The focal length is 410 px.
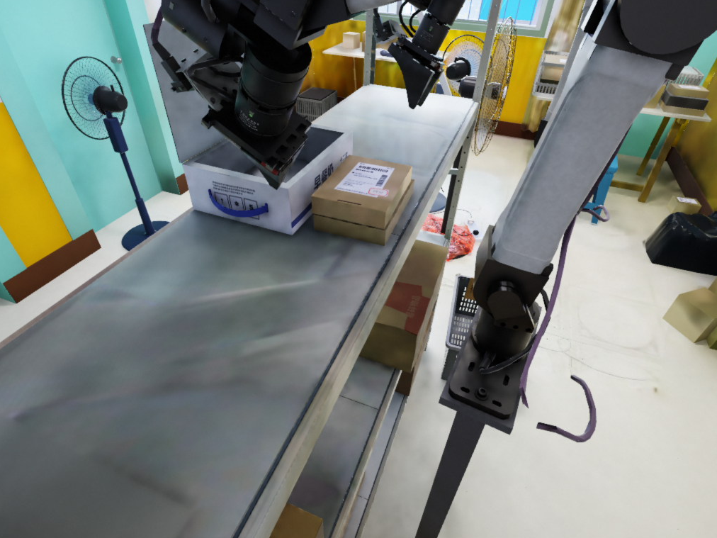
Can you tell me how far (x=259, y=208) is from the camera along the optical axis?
67.2 cm

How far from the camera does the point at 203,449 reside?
40.5cm

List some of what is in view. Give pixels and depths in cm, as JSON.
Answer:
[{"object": "grey metal rack", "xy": [353, 399], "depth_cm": 107.6}, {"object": "small flat brown box", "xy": [358, 183], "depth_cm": 71.1}]

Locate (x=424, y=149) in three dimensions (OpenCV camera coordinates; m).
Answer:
(0.162, -0.294, 1.003)

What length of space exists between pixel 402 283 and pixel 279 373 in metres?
0.753

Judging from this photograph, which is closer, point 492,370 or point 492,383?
point 492,370

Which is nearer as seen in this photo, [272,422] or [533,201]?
[533,201]

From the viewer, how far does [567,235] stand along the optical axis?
38.3 cm

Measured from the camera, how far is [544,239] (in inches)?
14.86

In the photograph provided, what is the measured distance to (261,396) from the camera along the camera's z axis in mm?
454

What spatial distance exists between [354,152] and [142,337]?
648 millimetres

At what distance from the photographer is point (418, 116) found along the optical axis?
3.906 feet

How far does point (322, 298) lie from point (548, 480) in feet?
5.088

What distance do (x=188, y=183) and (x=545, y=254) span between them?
1.948 feet

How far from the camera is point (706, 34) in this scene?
24.8cm

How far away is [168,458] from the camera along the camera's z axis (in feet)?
1.304

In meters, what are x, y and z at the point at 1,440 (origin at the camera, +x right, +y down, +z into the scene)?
(-0.354, 0.170, 0.405)
